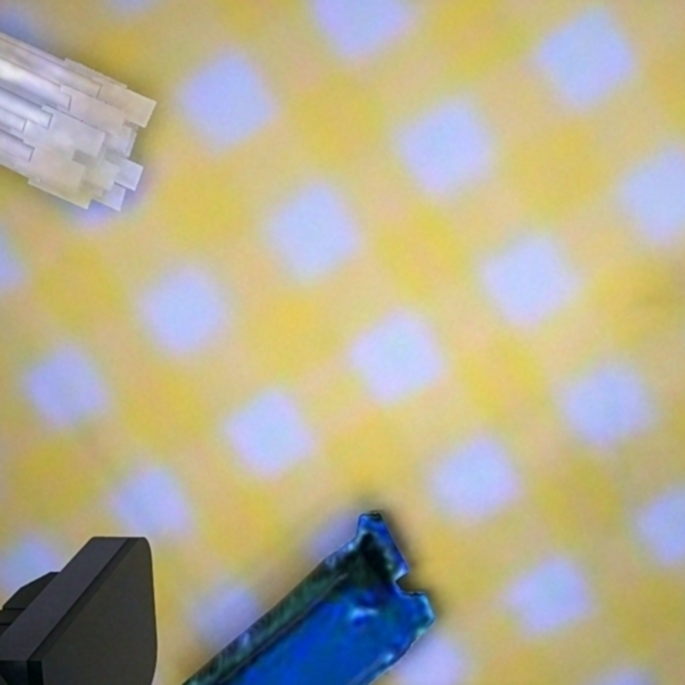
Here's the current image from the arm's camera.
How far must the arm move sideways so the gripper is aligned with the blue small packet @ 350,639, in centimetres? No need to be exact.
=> Left 4 centimetres
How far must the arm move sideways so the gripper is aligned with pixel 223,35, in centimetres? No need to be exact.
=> Left 8 centimetres
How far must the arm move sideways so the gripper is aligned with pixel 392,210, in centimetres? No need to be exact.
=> Left 3 centimetres
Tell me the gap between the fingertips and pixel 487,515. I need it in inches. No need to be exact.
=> 9 inches
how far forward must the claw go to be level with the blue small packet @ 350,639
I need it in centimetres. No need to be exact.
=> 21 centimetres
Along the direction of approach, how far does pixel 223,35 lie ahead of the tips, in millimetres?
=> 223 millimetres
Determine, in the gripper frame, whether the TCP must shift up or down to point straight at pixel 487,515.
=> Down
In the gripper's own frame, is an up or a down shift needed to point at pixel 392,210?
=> Up
